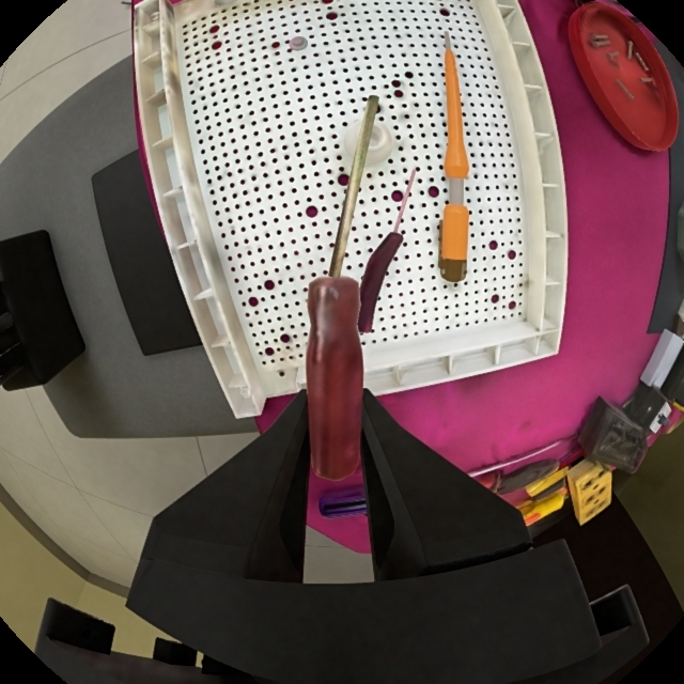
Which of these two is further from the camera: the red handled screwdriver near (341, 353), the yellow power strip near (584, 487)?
The yellow power strip is further away.
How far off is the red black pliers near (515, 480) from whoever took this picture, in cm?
Somewhere near 20.1 centimetres.
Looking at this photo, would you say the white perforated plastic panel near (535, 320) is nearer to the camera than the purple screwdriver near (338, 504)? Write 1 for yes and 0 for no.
1
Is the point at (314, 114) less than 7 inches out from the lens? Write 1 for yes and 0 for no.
1
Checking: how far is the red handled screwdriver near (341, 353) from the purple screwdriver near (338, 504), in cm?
About 15.4 centimetres.
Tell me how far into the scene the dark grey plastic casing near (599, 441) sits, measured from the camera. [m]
It's about 0.163 metres away.
